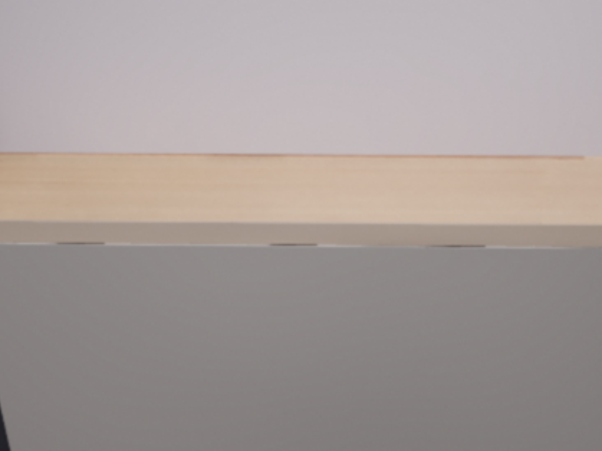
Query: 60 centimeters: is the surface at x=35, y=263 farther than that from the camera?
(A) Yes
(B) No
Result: A
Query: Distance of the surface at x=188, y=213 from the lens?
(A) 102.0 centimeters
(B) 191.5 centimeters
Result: A
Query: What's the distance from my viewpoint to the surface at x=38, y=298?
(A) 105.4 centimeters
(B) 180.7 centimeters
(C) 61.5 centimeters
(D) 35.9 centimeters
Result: A
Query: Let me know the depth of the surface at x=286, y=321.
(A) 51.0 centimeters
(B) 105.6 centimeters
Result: B
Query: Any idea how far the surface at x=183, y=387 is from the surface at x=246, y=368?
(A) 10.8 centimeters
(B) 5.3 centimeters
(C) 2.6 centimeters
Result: C
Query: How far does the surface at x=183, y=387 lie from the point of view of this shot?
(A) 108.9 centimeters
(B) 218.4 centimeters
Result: A
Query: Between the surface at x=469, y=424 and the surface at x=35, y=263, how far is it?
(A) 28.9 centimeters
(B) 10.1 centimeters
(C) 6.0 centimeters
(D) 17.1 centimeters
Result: D
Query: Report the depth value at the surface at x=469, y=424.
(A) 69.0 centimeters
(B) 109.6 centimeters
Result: B
